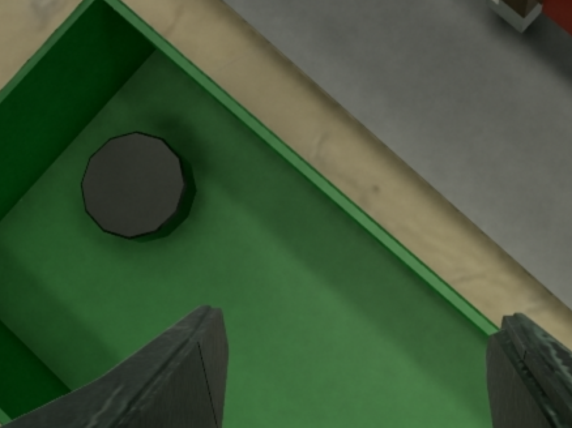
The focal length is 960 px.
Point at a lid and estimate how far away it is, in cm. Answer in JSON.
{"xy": [123, 185], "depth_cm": 37.7}
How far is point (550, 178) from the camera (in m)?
0.381
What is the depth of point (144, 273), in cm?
40.0
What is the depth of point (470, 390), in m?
0.377
